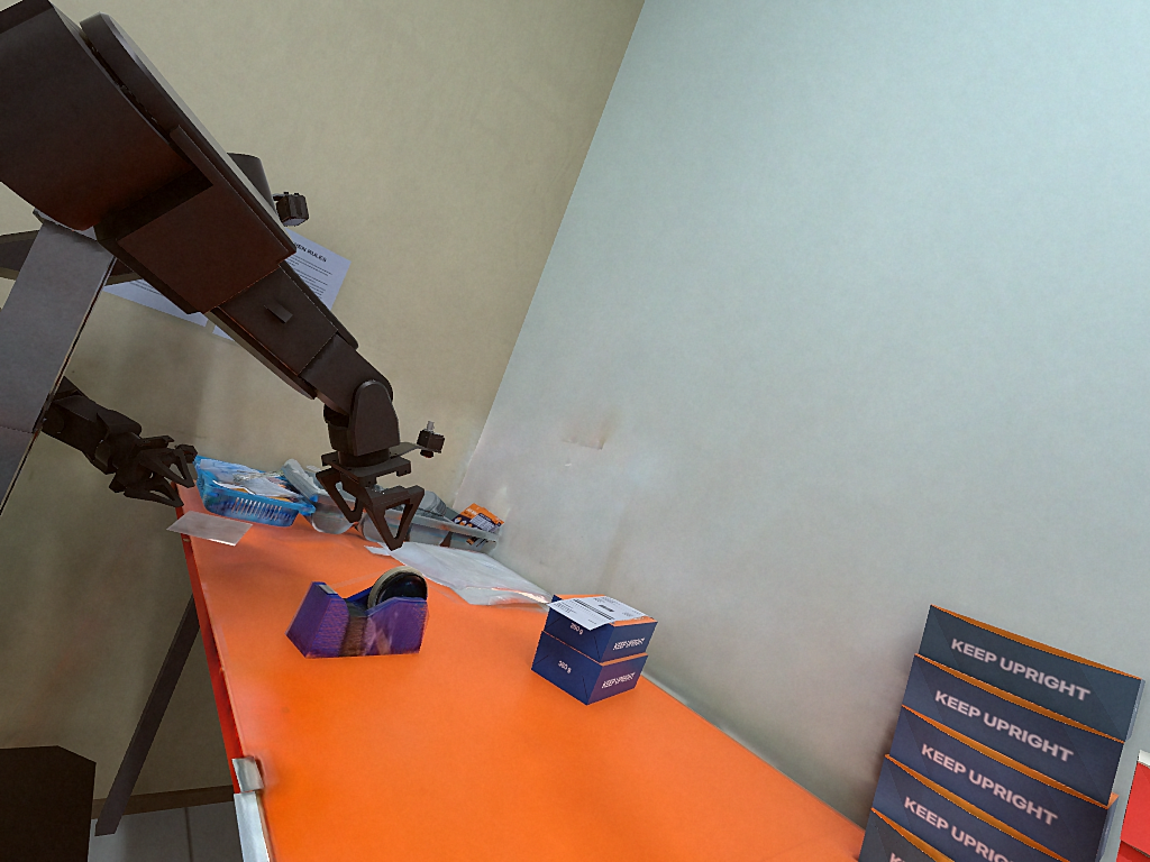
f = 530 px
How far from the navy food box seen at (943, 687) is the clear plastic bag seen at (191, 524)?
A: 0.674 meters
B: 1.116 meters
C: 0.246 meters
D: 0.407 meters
B
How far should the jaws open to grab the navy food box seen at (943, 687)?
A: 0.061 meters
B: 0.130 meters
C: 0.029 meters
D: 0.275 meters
A
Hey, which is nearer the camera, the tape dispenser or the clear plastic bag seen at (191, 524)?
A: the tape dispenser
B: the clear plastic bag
A
